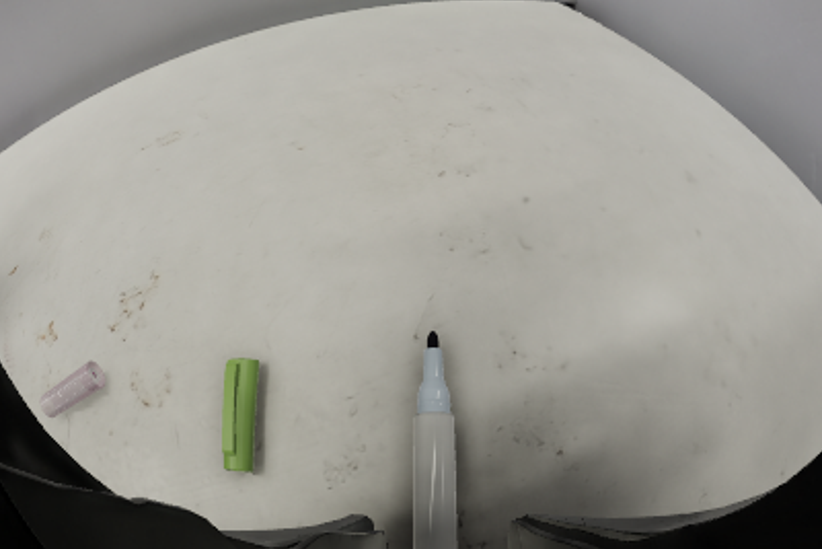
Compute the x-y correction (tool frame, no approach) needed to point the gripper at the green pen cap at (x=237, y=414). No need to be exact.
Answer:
7 cm left and 1 cm up, roughly.
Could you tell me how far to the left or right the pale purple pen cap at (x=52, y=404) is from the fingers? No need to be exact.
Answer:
About 17 cm left.
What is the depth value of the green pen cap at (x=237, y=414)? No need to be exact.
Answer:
Depth: 11 cm.
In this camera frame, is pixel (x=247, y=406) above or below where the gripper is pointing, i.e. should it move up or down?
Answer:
Looks like up.
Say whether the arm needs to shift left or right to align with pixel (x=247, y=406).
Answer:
Left, that's it.
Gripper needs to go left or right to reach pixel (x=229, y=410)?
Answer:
For pixel (x=229, y=410), it's left.
